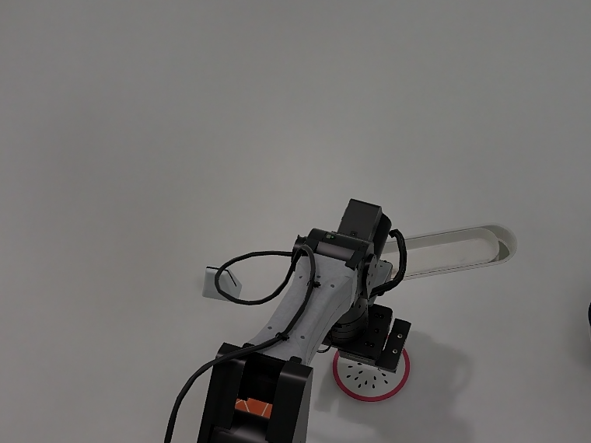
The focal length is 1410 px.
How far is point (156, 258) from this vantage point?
1.909 meters

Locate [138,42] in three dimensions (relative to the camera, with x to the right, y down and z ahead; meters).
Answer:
(-0.236, -0.269, 2.114)

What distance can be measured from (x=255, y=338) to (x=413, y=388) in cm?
48.1

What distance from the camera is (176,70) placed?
2080 mm

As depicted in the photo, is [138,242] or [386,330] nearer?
[386,330]

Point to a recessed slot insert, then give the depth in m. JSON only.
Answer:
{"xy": [430, 259], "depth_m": 1.902}

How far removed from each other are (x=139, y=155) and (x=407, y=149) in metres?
0.381

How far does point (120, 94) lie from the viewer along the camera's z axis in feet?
6.773

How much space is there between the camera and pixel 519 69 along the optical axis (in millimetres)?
2030

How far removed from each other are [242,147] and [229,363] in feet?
2.375

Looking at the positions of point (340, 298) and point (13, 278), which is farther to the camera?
point (13, 278)

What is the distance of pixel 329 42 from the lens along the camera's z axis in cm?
208.5

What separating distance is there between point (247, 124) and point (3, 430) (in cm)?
55.5

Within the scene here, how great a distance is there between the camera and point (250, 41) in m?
2.098

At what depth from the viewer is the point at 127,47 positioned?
211.1cm

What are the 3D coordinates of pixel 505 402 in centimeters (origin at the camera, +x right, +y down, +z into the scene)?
(26.2, 22.6, 175.6)

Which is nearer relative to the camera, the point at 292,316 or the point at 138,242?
the point at 292,316

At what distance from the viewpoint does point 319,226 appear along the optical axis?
6.284ft
